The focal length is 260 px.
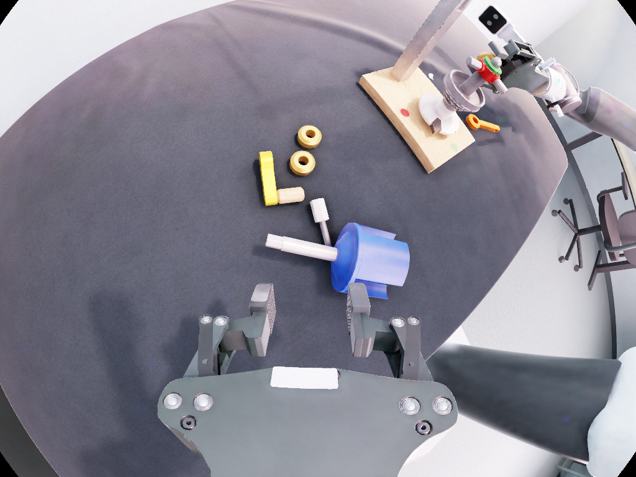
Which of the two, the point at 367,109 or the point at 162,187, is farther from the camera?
the point at 367,109

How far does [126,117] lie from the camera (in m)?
0.231

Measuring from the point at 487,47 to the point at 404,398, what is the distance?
0.760 m

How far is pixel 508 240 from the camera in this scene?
1.075 feet

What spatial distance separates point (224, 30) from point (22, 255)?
0.403 metres

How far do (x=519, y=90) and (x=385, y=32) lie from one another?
1.258 feet

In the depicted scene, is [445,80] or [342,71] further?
[342,71]

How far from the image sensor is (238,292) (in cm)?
23.4

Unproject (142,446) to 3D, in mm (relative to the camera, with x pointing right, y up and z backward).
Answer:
(-191, -226, -177)

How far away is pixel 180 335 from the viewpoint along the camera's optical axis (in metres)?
0.214

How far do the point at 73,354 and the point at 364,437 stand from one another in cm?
31.1

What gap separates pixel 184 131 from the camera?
0.246m

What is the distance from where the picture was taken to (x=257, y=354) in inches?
3.97

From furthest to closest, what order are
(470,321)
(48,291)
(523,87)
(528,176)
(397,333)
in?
1. (470,321)
2. (528,176)
3. (523,87)
4. (48,291)
5. (397,333)

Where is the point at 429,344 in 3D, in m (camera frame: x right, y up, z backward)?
(0.129, -0.122, -0.270)

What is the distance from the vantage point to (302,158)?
26.2cm

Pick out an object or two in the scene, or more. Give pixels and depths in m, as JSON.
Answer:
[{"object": "crank", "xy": [286, 194], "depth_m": 0.245}, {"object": "boot", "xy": [458, 76], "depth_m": 0.243}, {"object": "roller", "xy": [308, 128], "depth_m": 0.264}, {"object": "tulip joint housing", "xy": [358, 242], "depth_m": 0.204}, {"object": "pin", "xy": [319, 216], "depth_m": 0.250}, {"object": "orange rod", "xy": [471, 120], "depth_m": 0.336}]

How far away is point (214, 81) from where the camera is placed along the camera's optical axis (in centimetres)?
26.3
